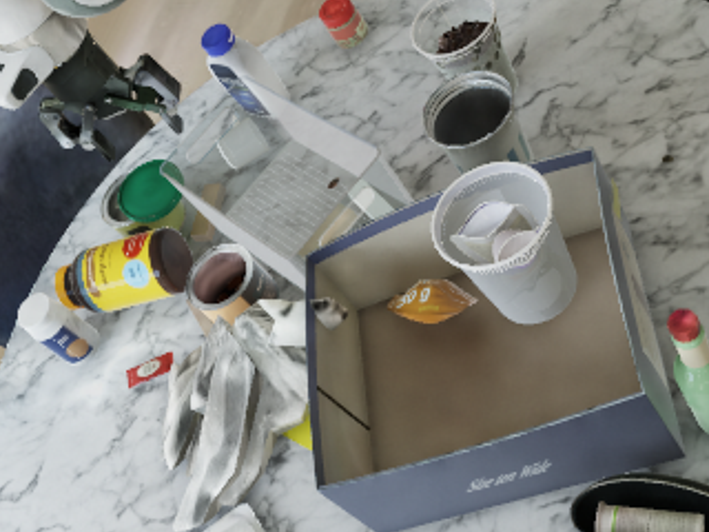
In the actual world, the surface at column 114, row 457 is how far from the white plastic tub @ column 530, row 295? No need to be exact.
approximately 0.5m
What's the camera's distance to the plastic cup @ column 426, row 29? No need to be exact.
approximately 1.3m
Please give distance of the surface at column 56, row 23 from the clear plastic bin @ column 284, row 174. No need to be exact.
approximately 0.4m
